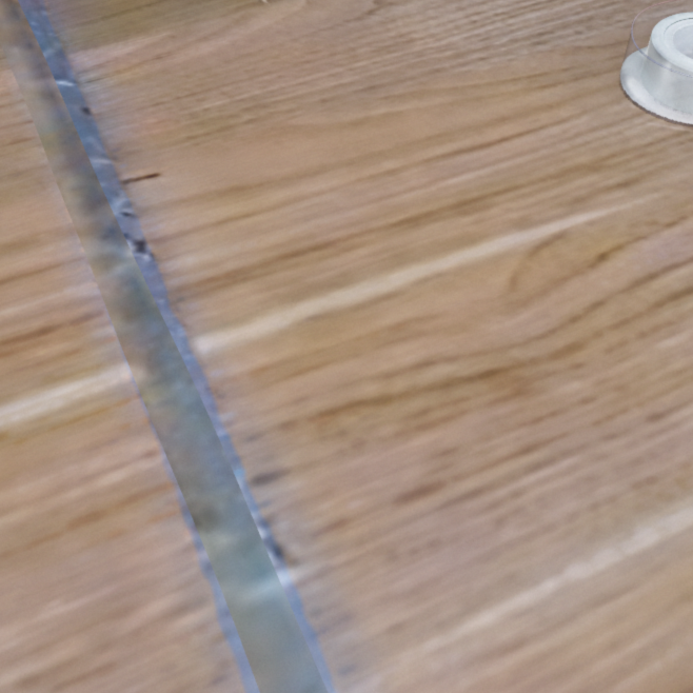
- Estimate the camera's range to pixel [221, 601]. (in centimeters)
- Approximately 21 centimetres.
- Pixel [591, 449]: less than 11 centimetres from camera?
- Nope.
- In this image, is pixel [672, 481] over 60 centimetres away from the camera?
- Nope.
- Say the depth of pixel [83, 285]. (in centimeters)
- Approximately 28 centimetres.
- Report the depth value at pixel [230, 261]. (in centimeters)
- Approximately 28 centimetres.
